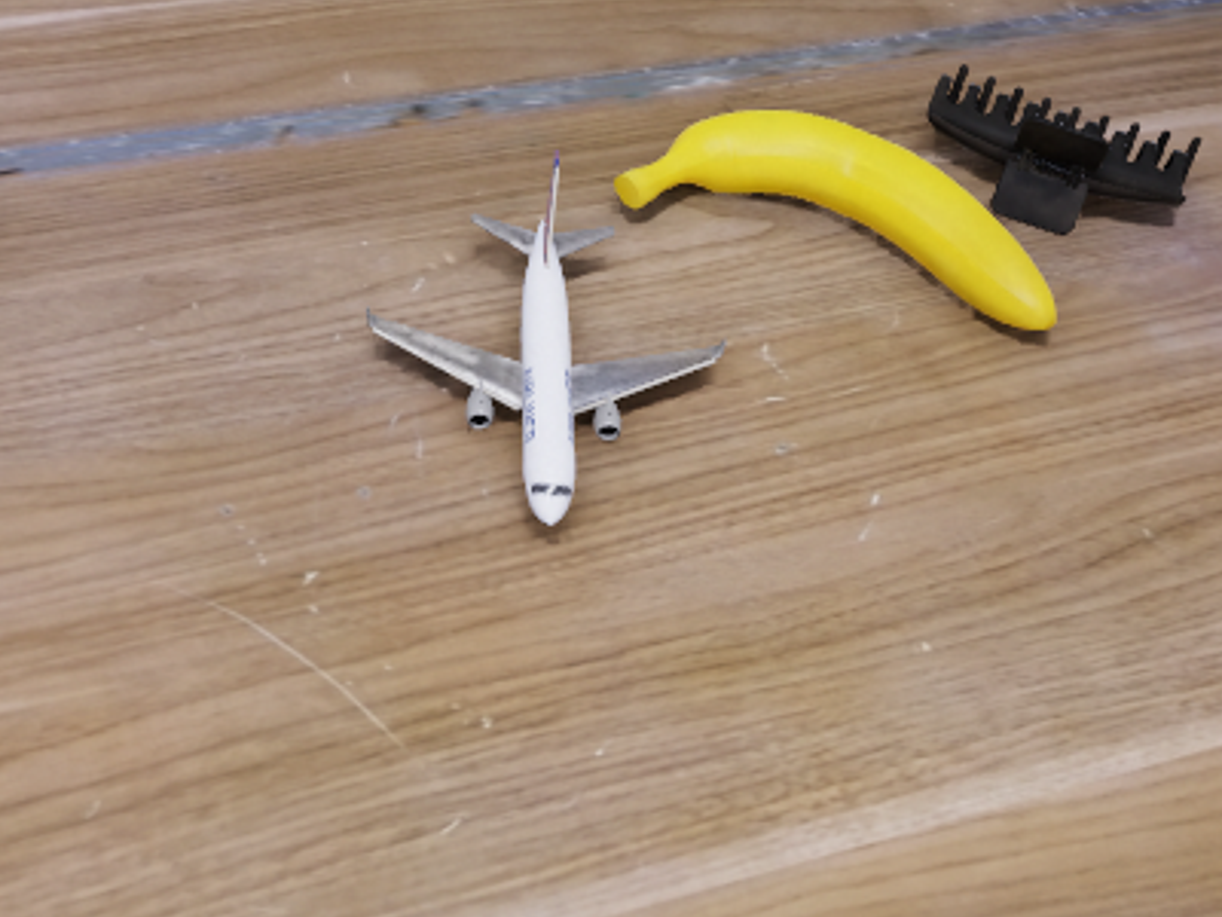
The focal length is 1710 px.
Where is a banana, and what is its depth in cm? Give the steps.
Pixel: (832, 163)
Edge pixels: (672, 144), (1029, 255)
Span in pixels = sqrt((1029 - 672)^2 + (255 - 144)^2) = 374 px
Actual span ≈ 14.3 cm
Distance = focal length * actual span / span in pixels = 1710 * 14.3 / 374 = 65.4 cm
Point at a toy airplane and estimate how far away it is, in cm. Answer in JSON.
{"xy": [545, 389], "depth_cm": 57.0}
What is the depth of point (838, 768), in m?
0.502
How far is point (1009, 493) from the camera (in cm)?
59.0
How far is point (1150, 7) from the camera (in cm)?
84.3
